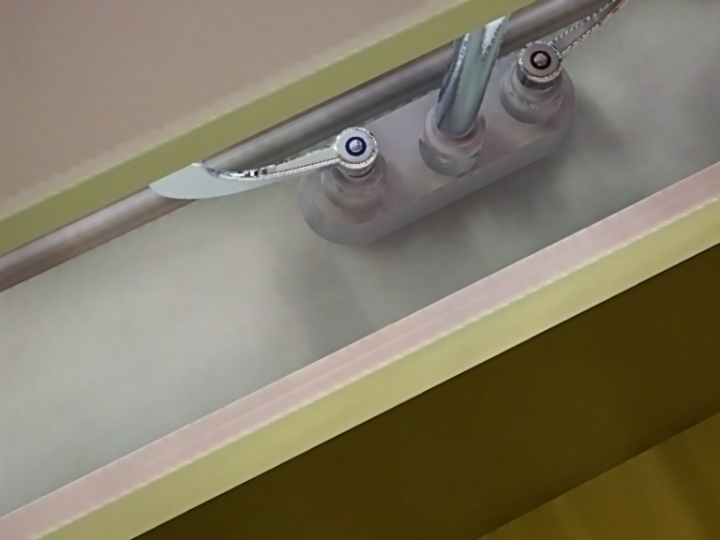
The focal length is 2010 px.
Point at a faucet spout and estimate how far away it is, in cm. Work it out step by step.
Location: (476, 46)
Endpoints: (447, 64), (489, 78)
Span in pixels = √((489 - 447)² + (78 - 64)²) = 44 px
True span ≈ 2.0 cm
Distance from the camera = focal length · true span / span in pixels = 2010 · 2.0 / 44 = 91.4 cm
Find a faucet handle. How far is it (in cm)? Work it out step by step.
Location: (194, 180)
Endpoints: (157, 194), (377, 146)
Span in pixels = √((377 - 157)² + (194 - 146)²) = 225 px
True span ≈ 10.8 cm
Distance from the camera = focal length · true span / span in pixels = 2010 · 10.8 / 225 = 96.5 cm
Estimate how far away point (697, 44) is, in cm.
105.5
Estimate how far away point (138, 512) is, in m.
0.909
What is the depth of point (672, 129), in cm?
104.0
